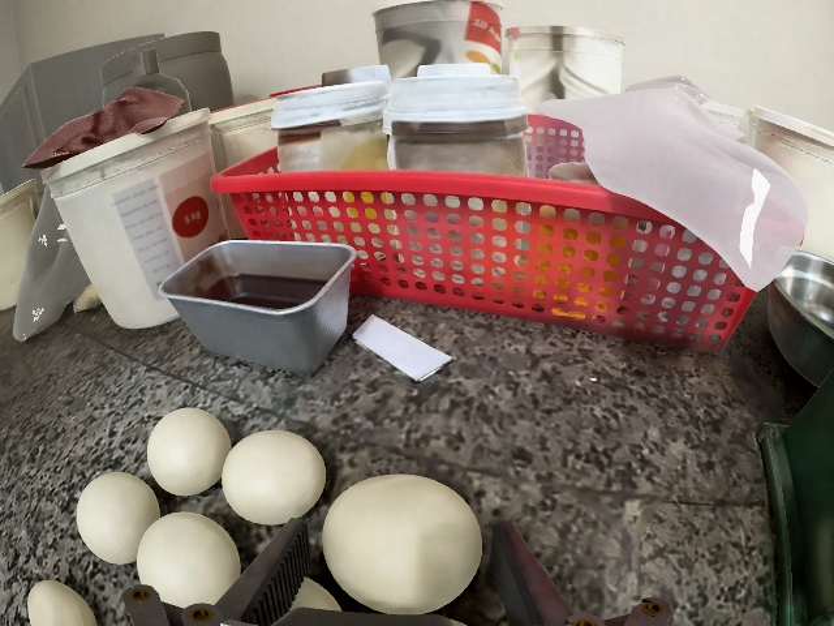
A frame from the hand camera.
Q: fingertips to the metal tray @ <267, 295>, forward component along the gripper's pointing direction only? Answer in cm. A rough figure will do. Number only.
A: 16
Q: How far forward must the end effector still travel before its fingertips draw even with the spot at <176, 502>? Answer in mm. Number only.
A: 29
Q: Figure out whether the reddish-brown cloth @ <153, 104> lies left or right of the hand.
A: left
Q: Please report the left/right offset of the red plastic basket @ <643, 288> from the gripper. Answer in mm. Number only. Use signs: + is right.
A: 156
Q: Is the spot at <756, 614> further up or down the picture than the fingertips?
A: down
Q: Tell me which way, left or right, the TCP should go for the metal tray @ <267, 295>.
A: left
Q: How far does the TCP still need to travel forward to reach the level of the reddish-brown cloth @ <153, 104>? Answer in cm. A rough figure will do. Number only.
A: 12
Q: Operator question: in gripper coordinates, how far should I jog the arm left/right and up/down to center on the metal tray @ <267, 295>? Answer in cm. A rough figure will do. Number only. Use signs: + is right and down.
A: (-12, -12)
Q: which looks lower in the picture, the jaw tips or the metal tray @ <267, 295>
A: the jaw tips
